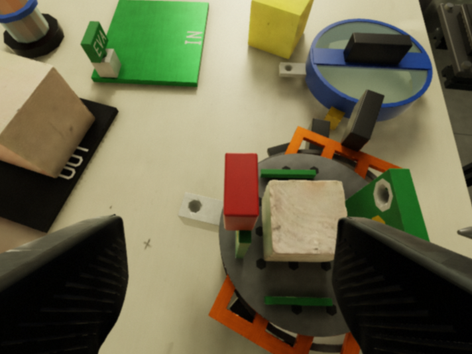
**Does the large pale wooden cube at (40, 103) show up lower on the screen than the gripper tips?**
Nope

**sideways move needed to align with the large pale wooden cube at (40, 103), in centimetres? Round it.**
16 cm to the left

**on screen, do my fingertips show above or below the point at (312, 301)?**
Above

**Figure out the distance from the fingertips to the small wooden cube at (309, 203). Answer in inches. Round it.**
3 in

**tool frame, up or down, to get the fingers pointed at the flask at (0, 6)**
Up

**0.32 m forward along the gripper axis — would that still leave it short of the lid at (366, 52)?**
Nope

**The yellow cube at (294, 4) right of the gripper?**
Yep

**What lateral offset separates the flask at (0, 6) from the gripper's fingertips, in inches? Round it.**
10 in to the left

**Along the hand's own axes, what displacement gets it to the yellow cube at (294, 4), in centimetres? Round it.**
7 cm to the right / 14 cm up / 27 cm forward

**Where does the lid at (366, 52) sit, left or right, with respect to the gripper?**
Right

